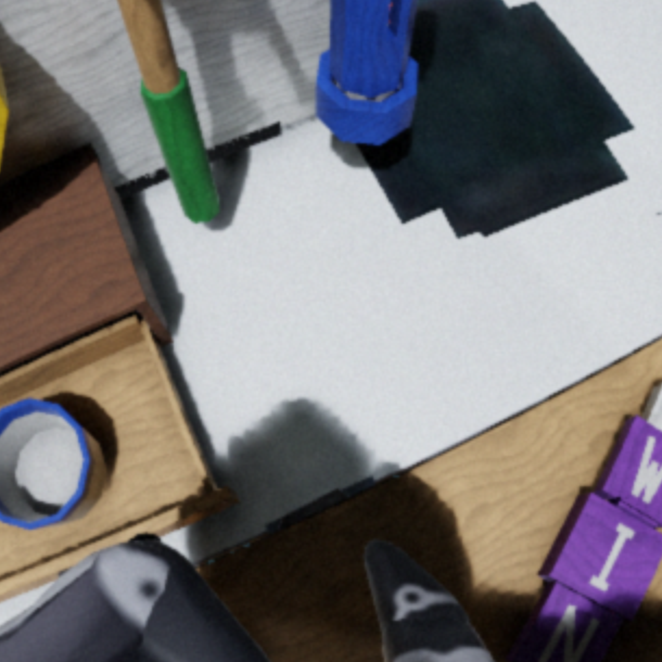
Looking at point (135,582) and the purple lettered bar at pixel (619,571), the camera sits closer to point (135,582).
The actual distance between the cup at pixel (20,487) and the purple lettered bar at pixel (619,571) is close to 24.5cm.
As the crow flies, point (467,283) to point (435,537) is 11.2cm.
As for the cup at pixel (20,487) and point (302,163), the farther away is point (302,163).
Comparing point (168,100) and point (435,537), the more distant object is point (435,537).
